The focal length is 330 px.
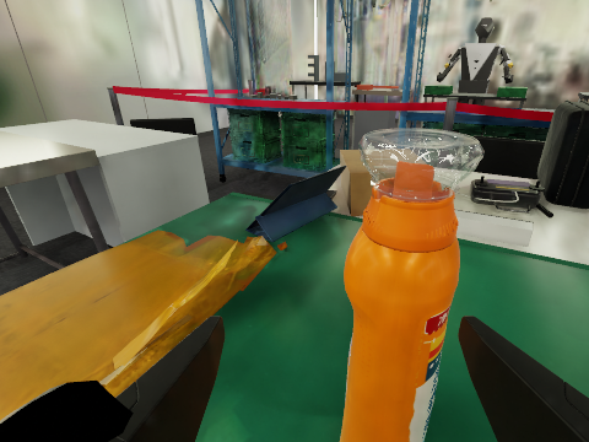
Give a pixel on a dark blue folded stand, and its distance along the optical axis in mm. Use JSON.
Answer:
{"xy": [301, 195], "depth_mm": 756}

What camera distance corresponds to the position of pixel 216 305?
1.704 ft

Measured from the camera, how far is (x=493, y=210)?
83.3 cm

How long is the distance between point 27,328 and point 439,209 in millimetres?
580

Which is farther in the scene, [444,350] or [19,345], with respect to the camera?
[19,345]

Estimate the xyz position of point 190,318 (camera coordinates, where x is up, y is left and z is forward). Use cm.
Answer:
(-14.0, 14.7, 48.5)

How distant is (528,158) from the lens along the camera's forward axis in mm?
1452

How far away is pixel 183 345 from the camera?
0.339 ft

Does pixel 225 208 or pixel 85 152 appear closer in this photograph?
pixel 225 208

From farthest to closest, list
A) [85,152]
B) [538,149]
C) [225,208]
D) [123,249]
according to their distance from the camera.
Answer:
[538,149] > [85,152] > [225,208] > [123,249]

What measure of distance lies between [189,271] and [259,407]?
1.011 feet

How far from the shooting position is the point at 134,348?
430 mm

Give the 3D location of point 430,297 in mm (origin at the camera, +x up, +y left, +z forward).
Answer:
(-42, -74, 174)

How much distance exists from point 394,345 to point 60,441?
19.7 centimetres

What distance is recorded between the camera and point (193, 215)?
2.758 feet

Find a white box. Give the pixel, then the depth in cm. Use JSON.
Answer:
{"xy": [511, 231], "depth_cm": 66.3}

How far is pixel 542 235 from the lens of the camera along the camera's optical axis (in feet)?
2.306

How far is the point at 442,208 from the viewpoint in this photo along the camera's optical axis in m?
0.171

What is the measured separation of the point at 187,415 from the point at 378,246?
12.5 cm
